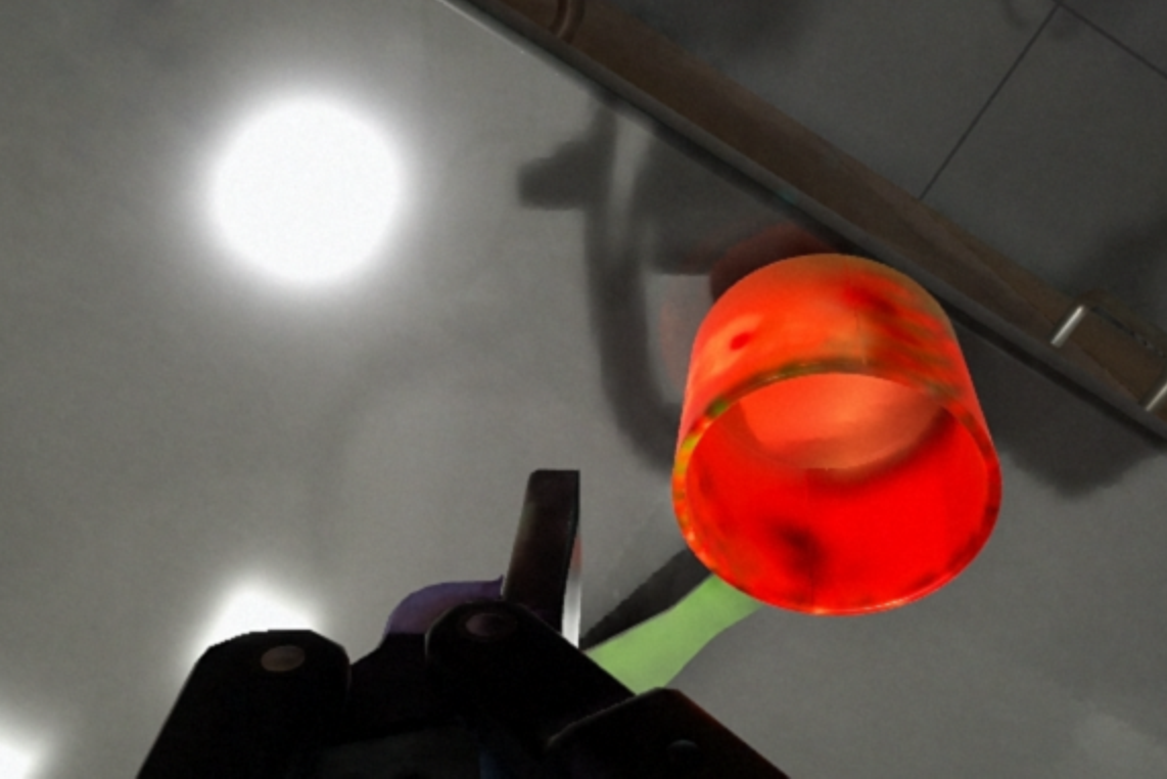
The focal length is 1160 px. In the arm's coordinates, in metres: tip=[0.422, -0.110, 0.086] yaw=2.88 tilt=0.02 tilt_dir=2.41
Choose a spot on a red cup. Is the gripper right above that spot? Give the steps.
Red cup: at (796, 407)
Where the gripper would land: (801, 352)
Error right in the picture ≈ 0.000 m
Error up in the picture ≈ -0.013 m
Picture right, in the arm's axes = (cos(yaw), sin(yaw)) = (cos(2.88), sin(2.88)) = (-0.966, 0.259)
Picture up, in the arm's axes = (-sin(yaw), cos(yaw)) = (-0.259, -0.966)
Move = error right × picture right + error up × picture up = 0.000 × (-0.966, 0.259) + (-0.013) × (-0.259, -0.966) = (0.003, 0.013) m
New position = tip + move = (0.422, -0.110) + (0.003, 0.013) = (0.425, -0.097) m
Distance to move = √(0.003² + 0.013²) = 0.013 m
Lined up (within 0.02 m)? 0.013 < 0.02, so yes
